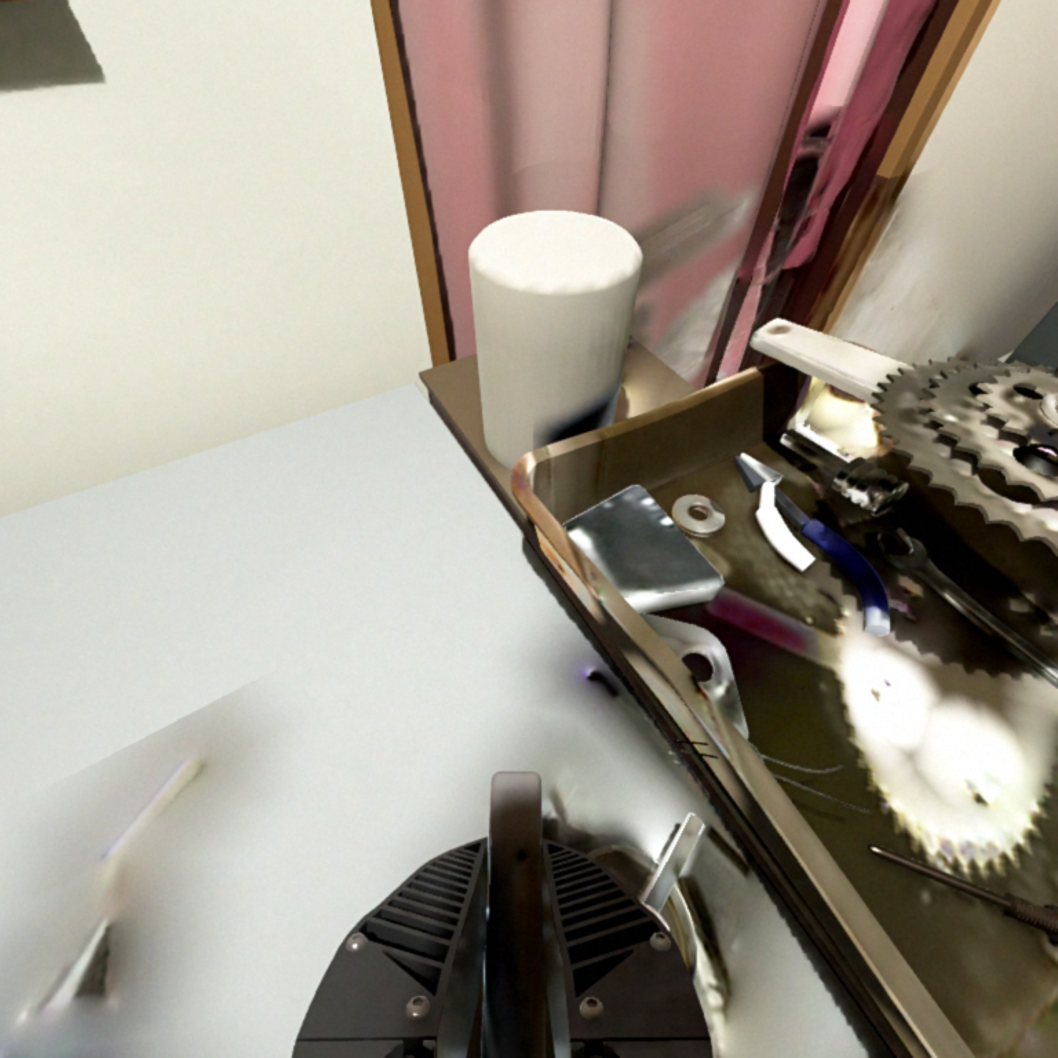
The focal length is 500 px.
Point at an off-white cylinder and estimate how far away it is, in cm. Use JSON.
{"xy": [564, 361], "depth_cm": 31.6}
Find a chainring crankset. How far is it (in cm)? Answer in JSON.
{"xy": [1006, 412], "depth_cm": 23.6}
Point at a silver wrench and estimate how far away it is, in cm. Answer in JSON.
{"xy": [920, 555], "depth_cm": 34.7}
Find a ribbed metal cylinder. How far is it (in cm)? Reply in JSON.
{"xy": [863, 481], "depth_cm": 36.1}
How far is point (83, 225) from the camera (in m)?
0.332
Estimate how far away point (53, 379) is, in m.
0.382
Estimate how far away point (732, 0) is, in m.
0.468
